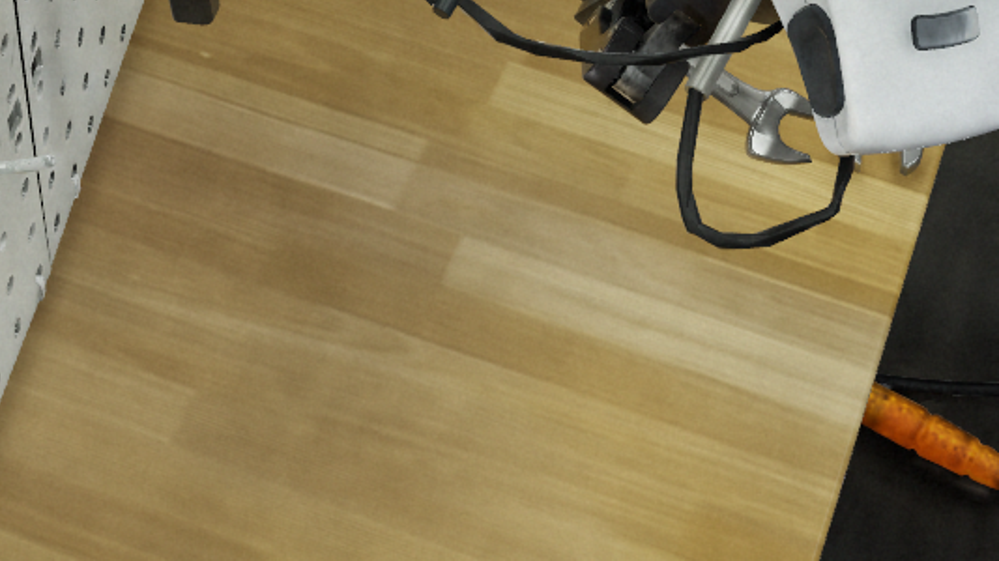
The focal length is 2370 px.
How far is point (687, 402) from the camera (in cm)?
88.9
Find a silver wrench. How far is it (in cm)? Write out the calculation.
Location: (758, 101)
Edge pixels: (752, 158), (772, 89)
Span in pixels = √((772 - 752)² + (158 - 89)²) = 72 px
Real span ≈ 2.7 cm
Depth = focal length · real span / span in pixels = 2370 · 2.7 / 72 = 88.9 cm
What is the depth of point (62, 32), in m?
0.872
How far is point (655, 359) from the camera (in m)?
0.901
